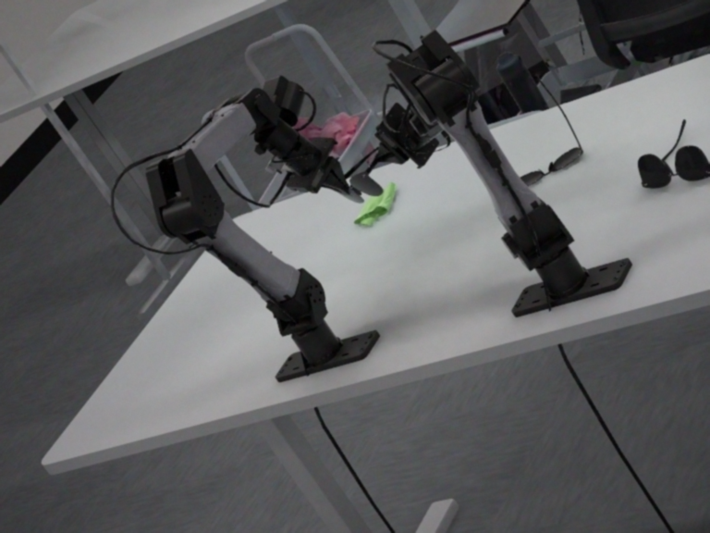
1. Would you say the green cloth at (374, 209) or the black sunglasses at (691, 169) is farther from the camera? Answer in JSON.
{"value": "green cloth"}
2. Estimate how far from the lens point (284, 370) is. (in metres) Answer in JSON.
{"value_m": 3.58}
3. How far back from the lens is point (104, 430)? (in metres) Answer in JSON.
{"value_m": 3.84}
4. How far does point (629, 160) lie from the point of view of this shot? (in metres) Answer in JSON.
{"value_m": 3.52}
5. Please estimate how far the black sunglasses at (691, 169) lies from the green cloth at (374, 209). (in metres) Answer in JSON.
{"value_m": 0.83}
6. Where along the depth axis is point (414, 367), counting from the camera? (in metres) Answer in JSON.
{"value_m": 3.32}
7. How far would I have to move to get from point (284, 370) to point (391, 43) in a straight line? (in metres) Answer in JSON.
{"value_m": 0.69}
